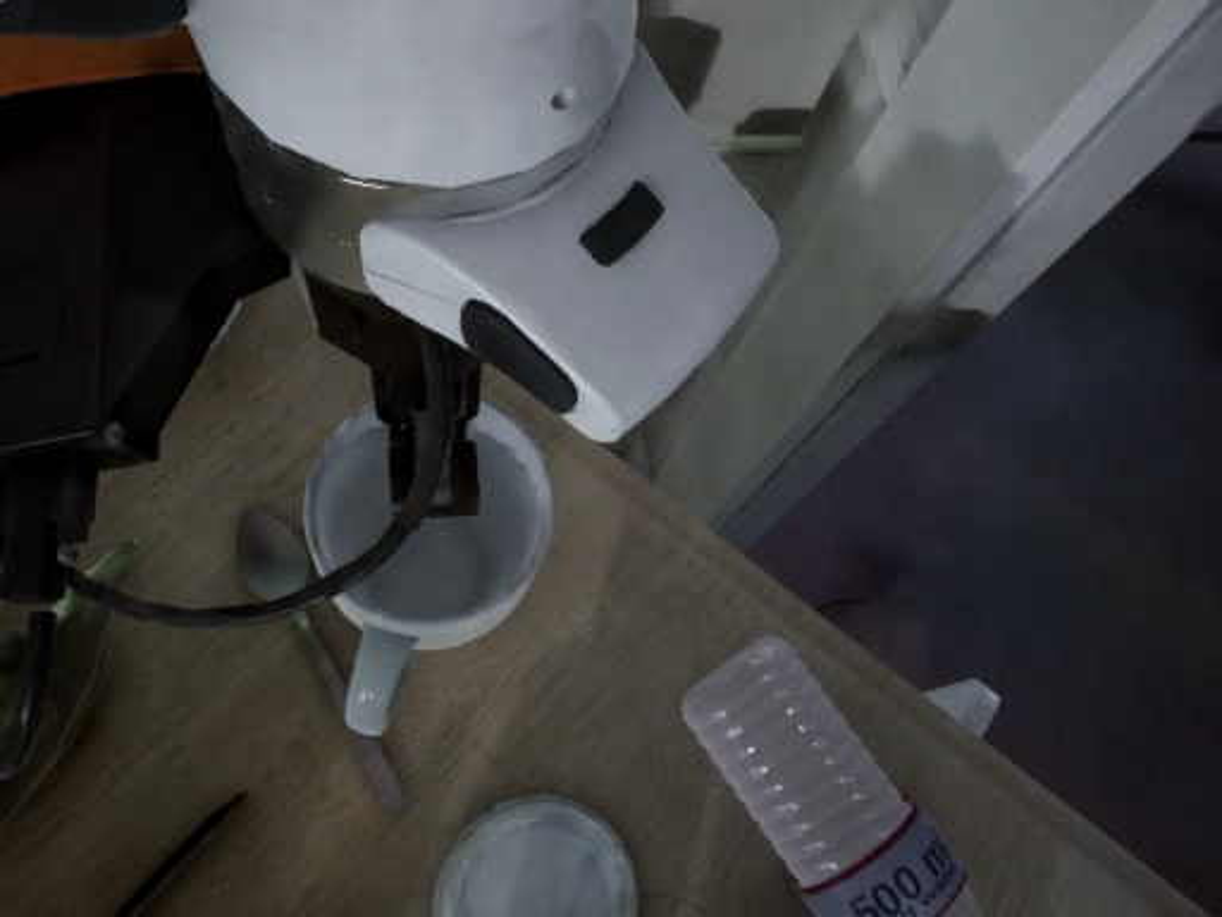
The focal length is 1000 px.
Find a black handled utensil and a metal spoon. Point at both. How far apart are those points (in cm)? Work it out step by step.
Black handled utensil: pixel (201, 834), depth ≈ 39.7 cm
Metal spoon: pixel (261, 562), depth ≈ 46.4 cm
Offset in the image plane ≈ 10.1 cm
Depth offset = 46.4 − 39.7 = 6.7 cm
Straight-line distance = √(offset in the image plane² + depth offset²) = √(10.1² + 6.7²) = 12.1 cm
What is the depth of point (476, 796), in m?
0.447
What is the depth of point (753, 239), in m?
0.225
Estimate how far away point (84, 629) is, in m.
0.401
